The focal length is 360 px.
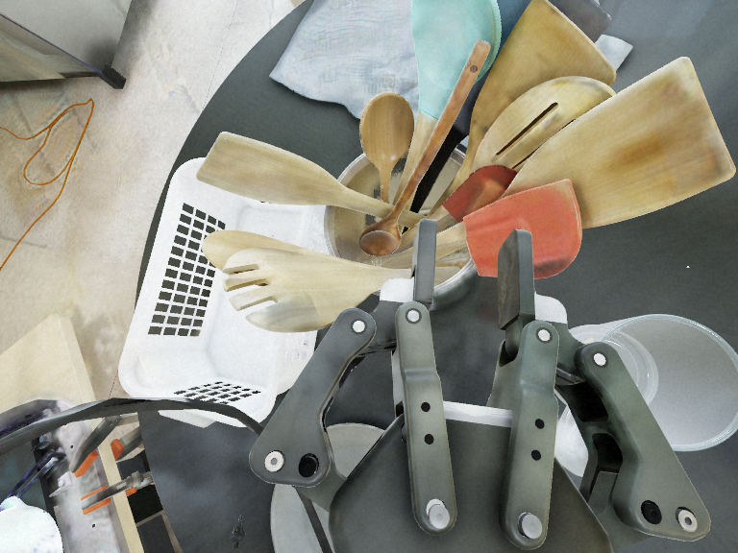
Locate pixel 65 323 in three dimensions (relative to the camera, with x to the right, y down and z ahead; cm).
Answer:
(-53.7, 8.3, 63.7)

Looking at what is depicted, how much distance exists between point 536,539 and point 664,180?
158mm

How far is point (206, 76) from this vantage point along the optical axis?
5.538 feet

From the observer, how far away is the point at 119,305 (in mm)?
1546

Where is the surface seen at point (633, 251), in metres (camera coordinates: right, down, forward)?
(0.286, -0.028, 0.389)

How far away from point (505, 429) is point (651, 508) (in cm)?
4.4

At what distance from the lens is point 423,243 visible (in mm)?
141

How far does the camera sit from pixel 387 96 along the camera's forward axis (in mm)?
275

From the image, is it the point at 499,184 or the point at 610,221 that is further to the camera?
the point at 499,184

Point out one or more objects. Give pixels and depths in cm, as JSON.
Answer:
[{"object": "wooden fork", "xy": [302, 281], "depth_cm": 21.8}, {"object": "flat wooden spatula", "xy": [675, 150], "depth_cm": 15.6}, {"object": "slotted wooden spoon", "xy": [581, 93], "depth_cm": 18.2}, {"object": "light brown spoon", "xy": [394, 128], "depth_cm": 30.3}]

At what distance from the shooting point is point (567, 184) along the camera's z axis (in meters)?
0.191

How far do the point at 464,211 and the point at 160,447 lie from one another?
0.510m

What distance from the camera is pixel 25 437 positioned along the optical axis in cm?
11.3

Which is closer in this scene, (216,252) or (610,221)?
(610,221)

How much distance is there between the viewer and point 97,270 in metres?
1.623

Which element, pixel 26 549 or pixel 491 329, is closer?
pixel 491 329

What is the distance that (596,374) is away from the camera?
119mm

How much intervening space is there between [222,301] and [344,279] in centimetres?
33.1
